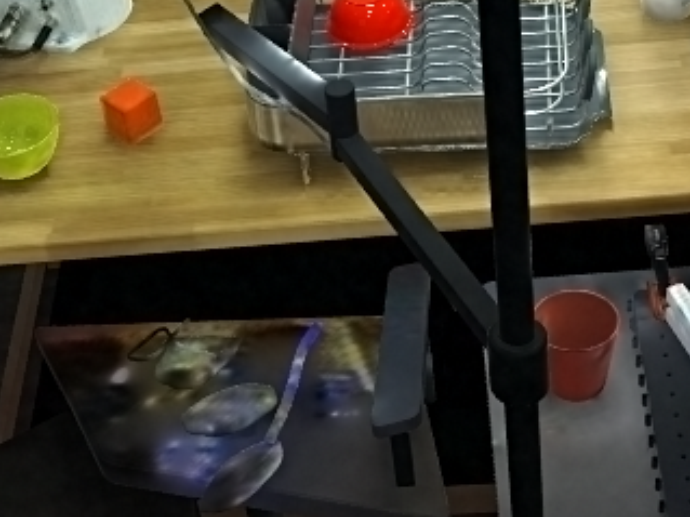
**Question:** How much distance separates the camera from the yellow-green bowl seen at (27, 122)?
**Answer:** 6.4 ft.

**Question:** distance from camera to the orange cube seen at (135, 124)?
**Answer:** 6.3 ft.

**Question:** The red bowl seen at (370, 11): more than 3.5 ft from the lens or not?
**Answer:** Yes.

